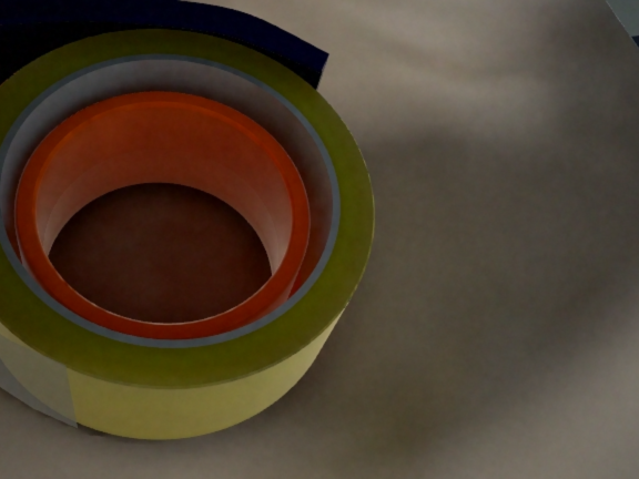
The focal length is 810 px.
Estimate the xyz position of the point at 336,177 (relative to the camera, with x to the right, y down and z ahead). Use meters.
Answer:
(0.004, -0.015, 0.201)

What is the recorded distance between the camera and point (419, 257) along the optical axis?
0.828 feet

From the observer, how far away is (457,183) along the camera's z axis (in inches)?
10.63

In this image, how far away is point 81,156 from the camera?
8.31 inches

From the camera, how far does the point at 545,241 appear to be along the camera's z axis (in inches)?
10.48

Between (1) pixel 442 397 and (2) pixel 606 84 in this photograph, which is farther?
(2) pixel 606 84

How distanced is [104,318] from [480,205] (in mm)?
137

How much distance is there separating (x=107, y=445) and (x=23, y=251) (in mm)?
56

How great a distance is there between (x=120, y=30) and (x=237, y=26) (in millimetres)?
32

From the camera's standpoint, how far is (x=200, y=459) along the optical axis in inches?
8.18

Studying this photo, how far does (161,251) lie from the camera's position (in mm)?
235

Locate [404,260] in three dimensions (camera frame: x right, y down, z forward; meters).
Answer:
(0.026, 0.006, 0.251)

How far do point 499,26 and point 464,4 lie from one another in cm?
1.6

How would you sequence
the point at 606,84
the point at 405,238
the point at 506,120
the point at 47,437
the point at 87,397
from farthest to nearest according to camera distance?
the point at 606,84 > the point at 506,120 > the point at 405,238 > the point at 47,437 > the point at 87,397

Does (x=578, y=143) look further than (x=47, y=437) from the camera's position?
Yes

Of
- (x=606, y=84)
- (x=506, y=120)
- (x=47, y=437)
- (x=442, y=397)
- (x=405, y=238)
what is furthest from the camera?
(x=606, y=84)

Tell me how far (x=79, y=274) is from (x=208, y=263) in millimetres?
36

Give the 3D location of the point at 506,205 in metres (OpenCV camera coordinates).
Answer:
(0.062, -0.011, 0.270)

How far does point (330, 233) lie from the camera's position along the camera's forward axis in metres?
0.193

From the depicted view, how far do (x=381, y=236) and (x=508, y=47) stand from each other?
10.8 cm

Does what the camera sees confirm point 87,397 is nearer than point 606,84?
Yes

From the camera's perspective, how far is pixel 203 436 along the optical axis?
0.692 ft

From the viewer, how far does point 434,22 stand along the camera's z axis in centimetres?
30.7
